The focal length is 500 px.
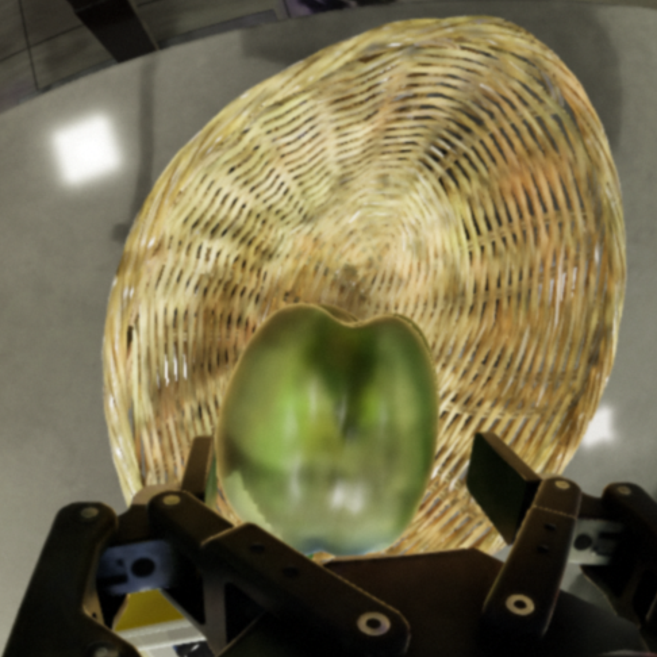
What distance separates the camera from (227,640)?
0.278 ft

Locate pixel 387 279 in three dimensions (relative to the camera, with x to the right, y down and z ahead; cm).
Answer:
(2.4, -2.0, 20.4)

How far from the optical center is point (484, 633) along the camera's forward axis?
68 mm

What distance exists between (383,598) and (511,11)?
0.244 meters

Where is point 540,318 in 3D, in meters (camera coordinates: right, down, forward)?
(0.084, -0.005, 0.185)

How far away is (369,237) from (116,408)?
0.119 meters

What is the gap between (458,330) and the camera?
0.210 metres

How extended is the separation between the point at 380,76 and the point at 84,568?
15.4 centimetres

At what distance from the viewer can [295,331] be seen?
148 mm

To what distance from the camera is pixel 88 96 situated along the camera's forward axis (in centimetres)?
17.6

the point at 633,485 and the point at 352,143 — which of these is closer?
the point at 633,485

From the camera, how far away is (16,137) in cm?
17.4

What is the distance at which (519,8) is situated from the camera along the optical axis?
195mm

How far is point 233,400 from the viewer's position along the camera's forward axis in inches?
6.02

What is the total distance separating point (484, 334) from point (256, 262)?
9.8 centimetres

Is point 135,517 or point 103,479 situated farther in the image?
point 103,479
